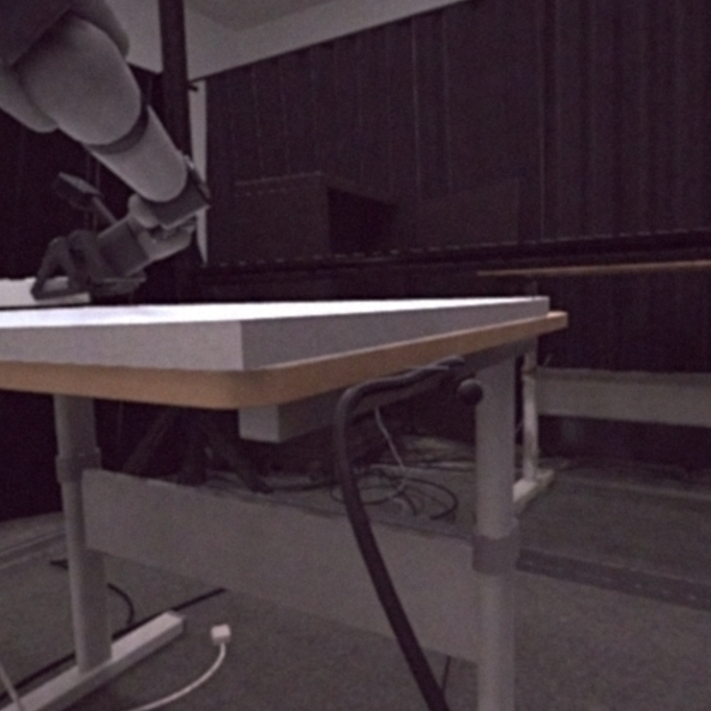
The desk cable at (360, 532) lies at roughly 22.9 centimetres from the camera.
The camera sees point (65, 684) at a depth of 99.2 centimetres.
Point (701, 604) is at a depth of 123.5 centimetres.
The 3D distance between the desk cable at (360, 532) and point (251, 511) comes to 62.1 centimetres.
